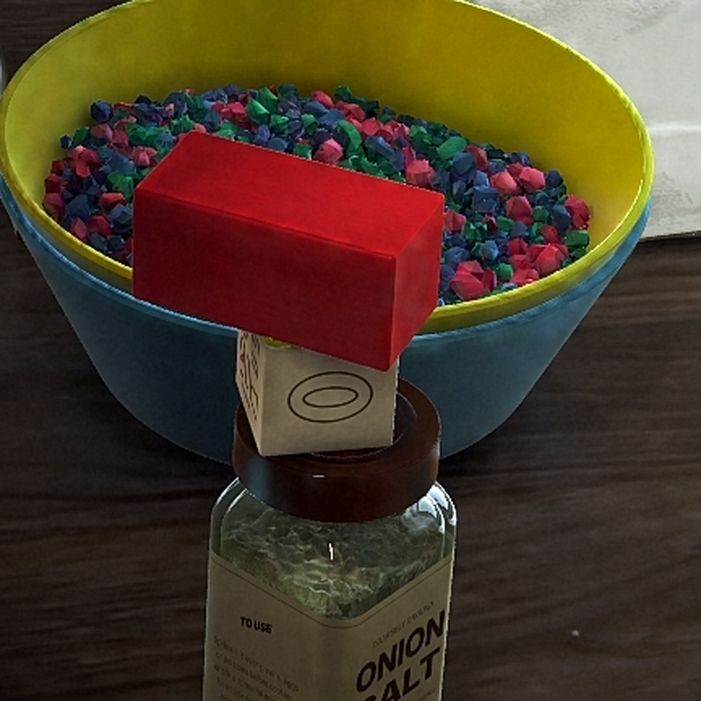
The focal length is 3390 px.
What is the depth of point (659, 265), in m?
1.01
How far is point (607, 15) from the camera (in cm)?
108.3
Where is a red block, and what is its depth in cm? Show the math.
Location: (310, 275)
Edge pixels: (133, 210), (437, 289)
Size in the image = √((437 - 133)² + (289 - 210)²) = 314 px
Physical size ≈ 6.6 cm
Distance from the camera = focal length · physical size / size in the image = 3390 · 6.6 / 314 = 71.3 cm
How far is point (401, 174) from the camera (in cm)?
95.4
